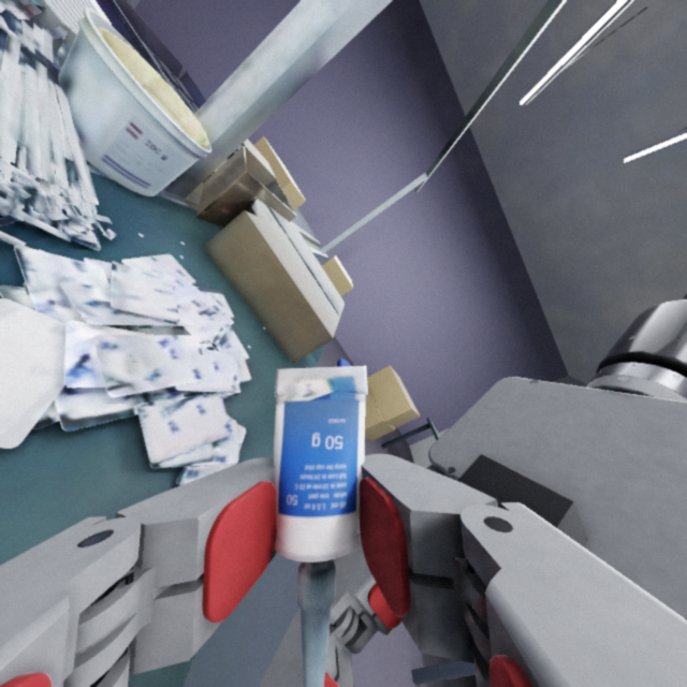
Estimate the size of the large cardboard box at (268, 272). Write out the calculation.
Real span ≈ 24.8 cm
Opposite edges: (229, 222), (324, 344)
Span in pixels = √((324 − 229)² + (344 − 222)²) = 155 px
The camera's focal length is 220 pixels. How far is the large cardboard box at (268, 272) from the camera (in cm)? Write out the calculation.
Depth = focal length × real span / span in pixels = 220 × 24.8 / 155 = 35.2 cm
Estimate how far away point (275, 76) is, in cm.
30.2
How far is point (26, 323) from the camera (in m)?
0.128
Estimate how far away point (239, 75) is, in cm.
30.4
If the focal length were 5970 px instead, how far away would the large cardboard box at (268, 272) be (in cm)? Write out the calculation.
Depth = focal length × real span / span in pixels = 5970 × 24.8 / 155 = 955.2 cm
